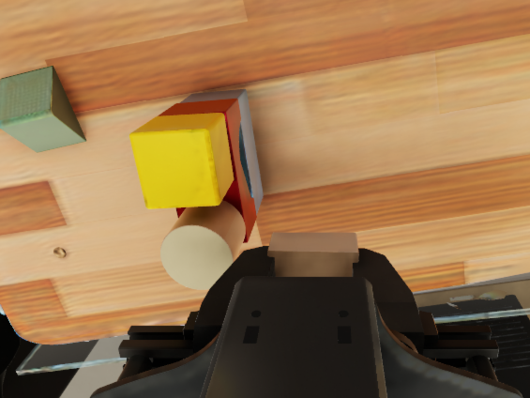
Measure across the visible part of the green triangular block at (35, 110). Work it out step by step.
True size ≈ 4.1 cm
Opposite edges: (26, 72), (46, 151)
Apparent size = sqrt((46 - 26)^2 + (151 - 72)^2) = 81 px
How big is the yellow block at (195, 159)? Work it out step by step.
True size ≈ 3.7 cm
Opposite edges: (137, 167), (230, 155)
Apparent size = sqrt((230 - 137)^2 + (167 - 155)^2) = 94 px
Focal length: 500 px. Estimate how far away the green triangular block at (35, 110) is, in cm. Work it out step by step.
Distance from the camera = focal length * true size / apparent size = 500 * 4.1 / 81 = 25.3 cm
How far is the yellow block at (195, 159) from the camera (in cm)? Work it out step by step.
Distance from the camera = focal length * true size / apparent size = 500 * 3.7 / 94 = 19.7 cm
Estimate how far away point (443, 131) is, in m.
0.26
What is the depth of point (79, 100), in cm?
25.9
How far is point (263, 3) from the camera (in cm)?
23.8
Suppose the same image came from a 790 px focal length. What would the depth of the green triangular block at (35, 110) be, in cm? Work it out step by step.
Distance from the camera = focal length * true size / apparent size = 790 * 4.1 / 81 = 40.0 cm
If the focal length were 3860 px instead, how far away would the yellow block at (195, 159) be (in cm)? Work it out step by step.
Distance from the camera = focal length * true size / apparent size = 3860 * 3.7 / 94 = 151.9 cm
